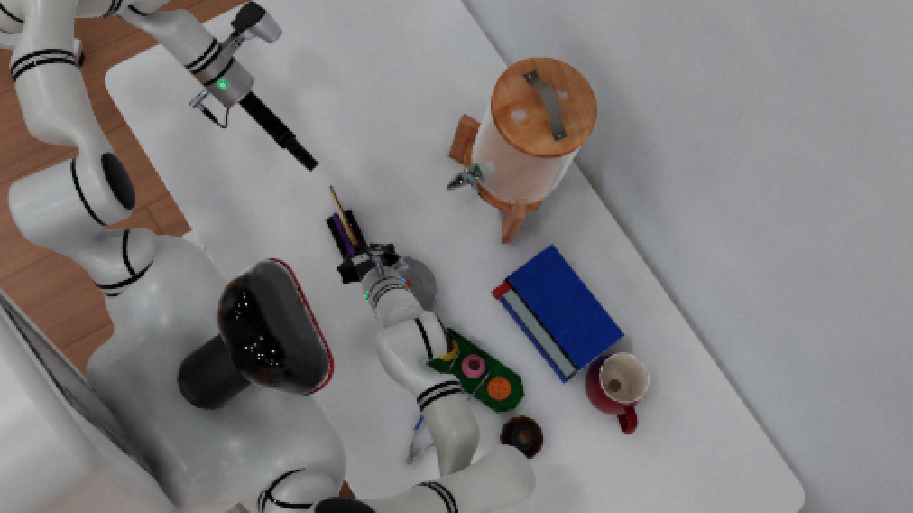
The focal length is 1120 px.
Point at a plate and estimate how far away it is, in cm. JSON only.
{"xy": [513, 400], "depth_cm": 175.6}
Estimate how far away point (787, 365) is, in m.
1.64
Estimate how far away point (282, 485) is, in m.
1.17
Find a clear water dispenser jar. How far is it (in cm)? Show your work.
Pixel: (493, 156)
Opposite edges: (473, 147), (553, 189)
Apparent size = √((553 − 473)² + (189 − 147)²) = 90 px
Physical size ≈ 14.0 cm
Depth = focal length × physical size / apparent size = 1120 × 14.0 / 90 = 174.2 cm
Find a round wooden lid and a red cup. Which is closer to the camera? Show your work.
Round wooden lid: at (553, 107), depth ≈ 155.5 cm
Red cup: at (605, 369), depth ≈ 179.5 cm
Compare the depths: 155.5 < 179.5
Closer to the camera: round wooden lid
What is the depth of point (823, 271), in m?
1.43
